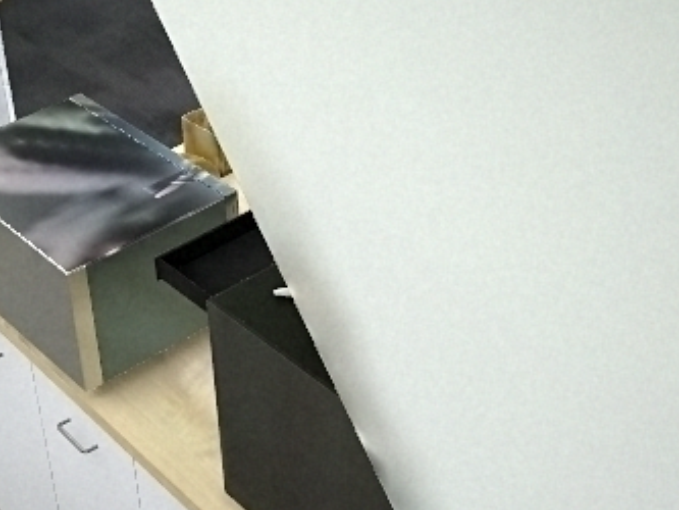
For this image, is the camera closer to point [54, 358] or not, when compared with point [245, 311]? no
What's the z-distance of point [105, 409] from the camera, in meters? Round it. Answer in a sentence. The camera is 2.5 m from point [105, 409].
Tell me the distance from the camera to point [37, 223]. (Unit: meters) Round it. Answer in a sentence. It's 2.5 m away.
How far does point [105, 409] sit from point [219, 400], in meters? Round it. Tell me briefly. Close to 0.4 m.
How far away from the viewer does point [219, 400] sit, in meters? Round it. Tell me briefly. Roughly 2.2 m.
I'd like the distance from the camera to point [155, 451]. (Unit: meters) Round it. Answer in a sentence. Its depth is about 2.4 m.
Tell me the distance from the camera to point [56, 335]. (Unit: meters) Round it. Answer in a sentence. I'd say 2.5 m.
